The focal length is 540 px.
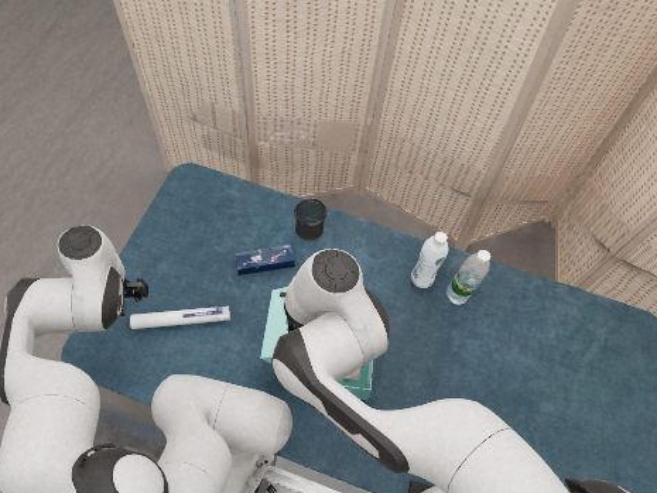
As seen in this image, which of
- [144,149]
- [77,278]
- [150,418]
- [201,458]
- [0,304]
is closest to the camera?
[201,458]

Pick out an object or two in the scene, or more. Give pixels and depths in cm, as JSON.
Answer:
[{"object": "black mesh pen holder", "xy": [307, 219], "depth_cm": 159.4}, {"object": "dark blue box", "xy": [273, 254], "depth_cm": 148.6}, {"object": "white bottle", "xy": [437, 252], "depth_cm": 134.2}, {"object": "clear water bottle", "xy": [476, 273], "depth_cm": 133.0}]

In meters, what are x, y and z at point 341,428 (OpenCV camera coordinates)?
(0.017, 0.240, 0.700)

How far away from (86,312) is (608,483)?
2.616ft

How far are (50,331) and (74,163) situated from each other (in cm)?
187.7

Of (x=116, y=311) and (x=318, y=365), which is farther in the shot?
(x=116, y=311)

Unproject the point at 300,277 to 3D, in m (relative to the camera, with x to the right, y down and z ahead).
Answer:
(-0.042, 0.046, 0.785)

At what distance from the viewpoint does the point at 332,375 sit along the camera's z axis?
2.438 ft

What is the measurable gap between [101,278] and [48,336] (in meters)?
1.435

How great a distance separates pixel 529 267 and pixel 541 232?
21.6cm

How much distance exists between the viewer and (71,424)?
0.678 meters

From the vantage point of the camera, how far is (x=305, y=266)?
30.34 inches

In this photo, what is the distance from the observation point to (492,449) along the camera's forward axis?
589 millimetres

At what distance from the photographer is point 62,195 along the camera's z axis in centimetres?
244.6

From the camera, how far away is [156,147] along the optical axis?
262.5cm

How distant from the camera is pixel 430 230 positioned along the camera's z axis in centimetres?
250.0

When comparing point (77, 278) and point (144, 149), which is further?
point (144, 149)

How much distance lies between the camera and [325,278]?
743 millimetres
